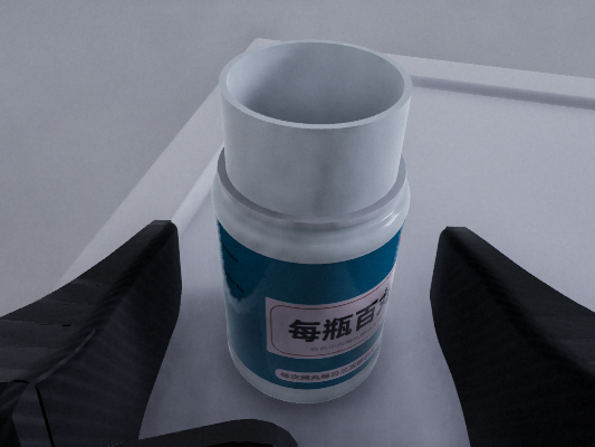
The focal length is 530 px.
Would pixel (387, 240) be more than 180 mm from the camera in this shot?
no
Judging from the image, how far is pixel (72, 331) from pixel (400, 208), in millimetres? Leave out the unit.
55
How far back from the lens is pixel (170, 359), in millimetres? Leave out the unit.
125
